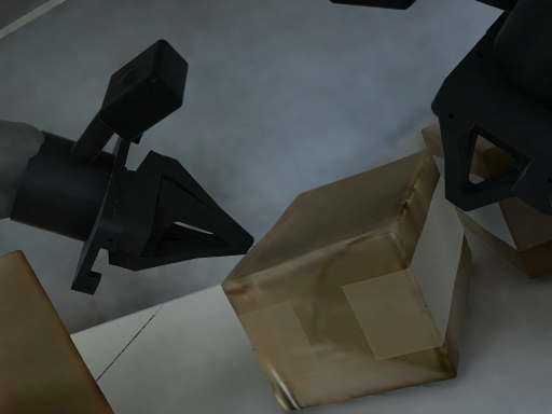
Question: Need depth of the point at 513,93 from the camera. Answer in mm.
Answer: 255 millimetres

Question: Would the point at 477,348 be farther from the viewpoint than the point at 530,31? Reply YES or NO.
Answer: YES

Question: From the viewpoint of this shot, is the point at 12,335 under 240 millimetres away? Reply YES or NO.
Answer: NO

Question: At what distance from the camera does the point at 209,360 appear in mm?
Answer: 478 millimetres

